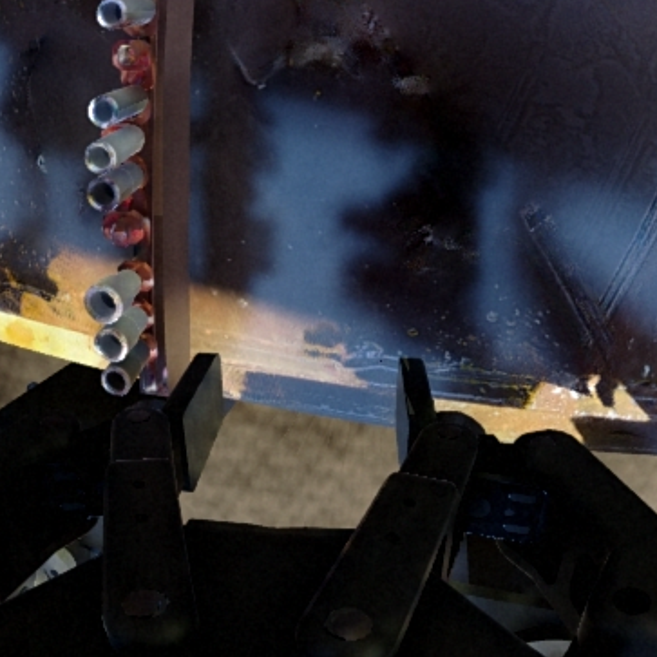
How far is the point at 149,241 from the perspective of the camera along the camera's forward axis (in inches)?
10.02

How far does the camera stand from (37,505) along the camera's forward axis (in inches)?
4.81

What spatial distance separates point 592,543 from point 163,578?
0.07 meters

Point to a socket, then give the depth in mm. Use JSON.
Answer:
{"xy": [120, 181], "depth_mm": 209}

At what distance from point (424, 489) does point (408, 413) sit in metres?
0.04

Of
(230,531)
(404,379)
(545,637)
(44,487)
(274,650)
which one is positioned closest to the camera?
(274,650)

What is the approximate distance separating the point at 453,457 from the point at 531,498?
18 mm

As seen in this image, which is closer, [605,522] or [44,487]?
[605,522]

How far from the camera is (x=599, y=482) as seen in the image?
0.10 meters

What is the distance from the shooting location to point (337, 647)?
2.55 inches

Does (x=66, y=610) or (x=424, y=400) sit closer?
(x=66, y=610)

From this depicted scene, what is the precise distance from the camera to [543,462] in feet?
0.35

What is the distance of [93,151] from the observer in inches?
8.02

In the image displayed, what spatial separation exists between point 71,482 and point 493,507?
8.6 cm

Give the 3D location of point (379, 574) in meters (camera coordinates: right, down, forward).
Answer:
(0.006, 0.034, 0.077)

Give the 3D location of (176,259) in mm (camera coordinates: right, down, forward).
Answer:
(-74, -32, 283)

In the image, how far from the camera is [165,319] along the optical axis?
0.27m

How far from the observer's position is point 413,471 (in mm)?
106
